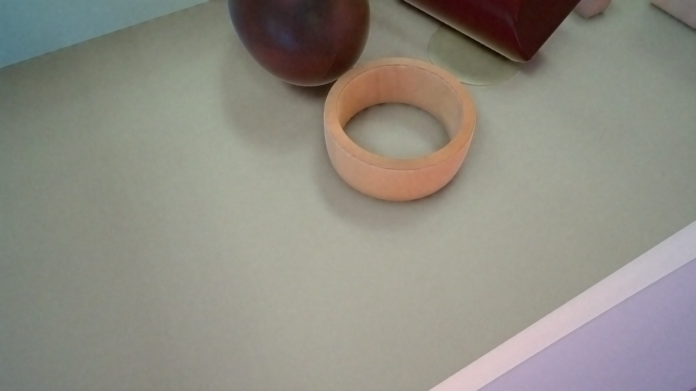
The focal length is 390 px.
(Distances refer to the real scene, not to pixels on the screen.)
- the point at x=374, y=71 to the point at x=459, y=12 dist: 4.1 cm
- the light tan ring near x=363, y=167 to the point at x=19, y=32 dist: 13.2 cm
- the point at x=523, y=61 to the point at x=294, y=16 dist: 7.5 cm
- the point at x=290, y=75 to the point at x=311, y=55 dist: 1.0 cm
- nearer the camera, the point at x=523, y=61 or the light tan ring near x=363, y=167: The light tan ring near x=363, y=167
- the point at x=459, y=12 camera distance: 13.1 cm
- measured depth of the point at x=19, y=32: 13.6 cm
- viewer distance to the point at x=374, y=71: 11.6 cm
